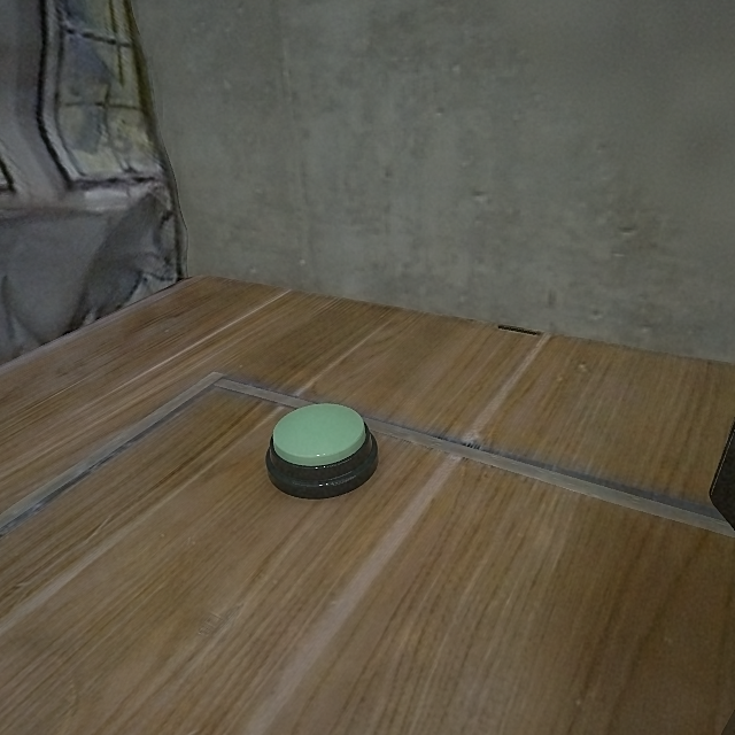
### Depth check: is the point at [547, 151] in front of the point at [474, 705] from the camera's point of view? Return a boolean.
False

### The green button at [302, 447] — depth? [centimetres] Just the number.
43.8

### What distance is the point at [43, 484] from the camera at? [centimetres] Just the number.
48.3

